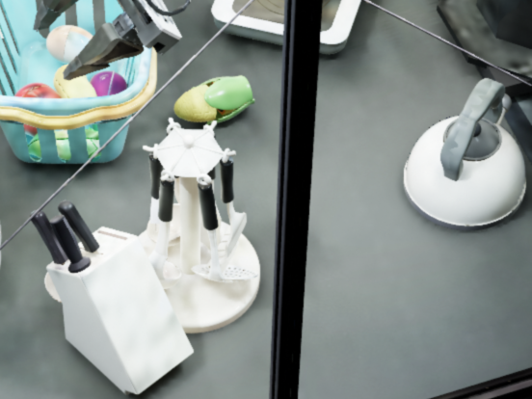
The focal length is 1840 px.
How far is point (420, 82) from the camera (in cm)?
199.5
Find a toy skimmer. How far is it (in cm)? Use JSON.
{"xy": [215, 274], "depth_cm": 176.5}
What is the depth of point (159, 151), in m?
1.692
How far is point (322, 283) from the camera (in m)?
1.840
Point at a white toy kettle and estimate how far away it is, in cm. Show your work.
Pixel: (431, 186)
Opposite edges: (422, 215), (510, 134)
Size in the image = √((510 − 422)² + (215 − 134)²) = 120 px
True size ≈ 12.0 cm
Depth = focal length × true size / size in the image = 1840 × 12.0 / 120 = 184.0 cm
